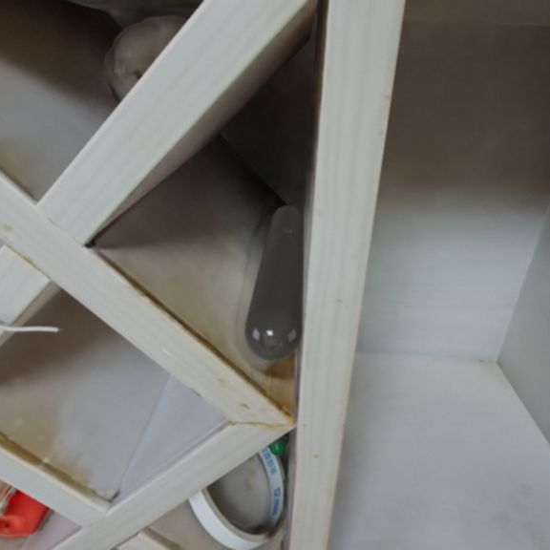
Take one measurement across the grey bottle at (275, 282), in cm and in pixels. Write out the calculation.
Real size ≈ 2.4 cm
Endpoints: (256, 282), (303, 283)
Size in the image = sqrt((303 - 256)^2 + (283 - 282)^2) = 47 px
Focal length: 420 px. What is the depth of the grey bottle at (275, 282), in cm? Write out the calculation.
Depth = focal length * real size / size in the image = 420 * 2.4 / 47 = 21.4 cm
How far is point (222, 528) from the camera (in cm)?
23.8
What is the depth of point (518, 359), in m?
0.45
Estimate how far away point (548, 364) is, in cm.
39.6
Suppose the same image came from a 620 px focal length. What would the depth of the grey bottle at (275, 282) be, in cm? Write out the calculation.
Depth = focal length * real size / size in the image = 620 * 2.4 / 47 = 31.7 cm
